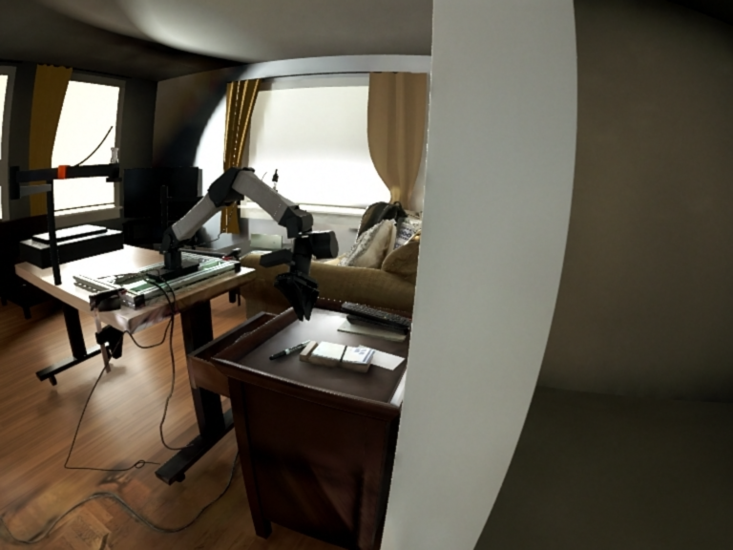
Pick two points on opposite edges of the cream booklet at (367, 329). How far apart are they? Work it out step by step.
True size ≈ 19.1 cm
Opposite edges: (340, 325), (405, 336)
Size in pixels = √((405 - 340)² + (336 - 325)²) = 66 px
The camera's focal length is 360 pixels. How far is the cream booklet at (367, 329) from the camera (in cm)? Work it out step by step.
Depth = focal length × true size / size in pixels = 360 × 19.1 / 66 = 104.2 cm
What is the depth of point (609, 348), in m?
1.754
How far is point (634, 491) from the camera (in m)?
1.039
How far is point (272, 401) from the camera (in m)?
0.752
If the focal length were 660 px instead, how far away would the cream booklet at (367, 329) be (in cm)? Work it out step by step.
Depth = focal length × true size / size in pixels = 660 × 19.1 / 66 = 191.0 cm
